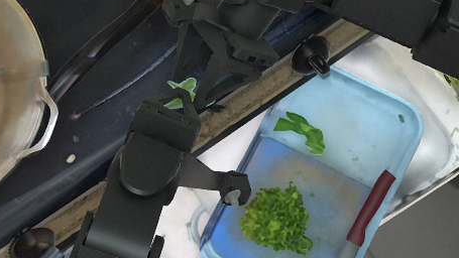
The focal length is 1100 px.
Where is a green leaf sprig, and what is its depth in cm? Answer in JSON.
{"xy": [298, 121], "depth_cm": 142.0}
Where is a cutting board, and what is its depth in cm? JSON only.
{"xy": [333, 202], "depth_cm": 137.2}
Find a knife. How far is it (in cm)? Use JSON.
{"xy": [385, 177], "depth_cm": 136.4}
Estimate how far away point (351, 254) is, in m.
1.351
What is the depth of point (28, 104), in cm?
125.3
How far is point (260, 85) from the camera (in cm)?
136.2
